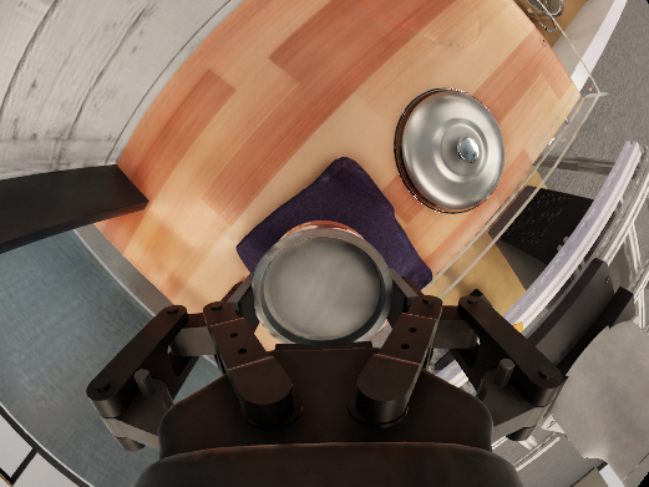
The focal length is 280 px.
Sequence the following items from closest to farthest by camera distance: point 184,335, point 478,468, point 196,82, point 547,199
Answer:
point 478,468 → point 184,335 → point 196,82 → point 547,199

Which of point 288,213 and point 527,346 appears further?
point 288,213

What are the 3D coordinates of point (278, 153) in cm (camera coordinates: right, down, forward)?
(-3.0, -5.8, 17.6)

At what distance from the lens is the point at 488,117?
0.525ft

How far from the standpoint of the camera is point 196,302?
0.675 ft

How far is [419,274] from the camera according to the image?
0.622 ft

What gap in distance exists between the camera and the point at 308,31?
151 millimetres

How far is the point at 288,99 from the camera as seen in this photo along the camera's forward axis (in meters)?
0.165

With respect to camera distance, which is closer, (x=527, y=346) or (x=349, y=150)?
(x=527, y=346)

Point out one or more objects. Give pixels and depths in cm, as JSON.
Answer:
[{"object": "silver pot lid", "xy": [466, 166], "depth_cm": 16.6}]

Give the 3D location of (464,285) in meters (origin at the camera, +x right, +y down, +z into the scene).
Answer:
(0.325, 0.099, 0.599)

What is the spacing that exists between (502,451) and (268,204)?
194.0cm

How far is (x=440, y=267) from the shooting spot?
7.89 inches

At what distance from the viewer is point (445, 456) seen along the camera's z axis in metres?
0.024

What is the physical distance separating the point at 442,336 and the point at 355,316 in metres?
0.048

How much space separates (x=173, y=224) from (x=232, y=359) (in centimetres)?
15.4

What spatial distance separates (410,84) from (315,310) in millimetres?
156

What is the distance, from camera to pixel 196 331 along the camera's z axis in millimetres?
100
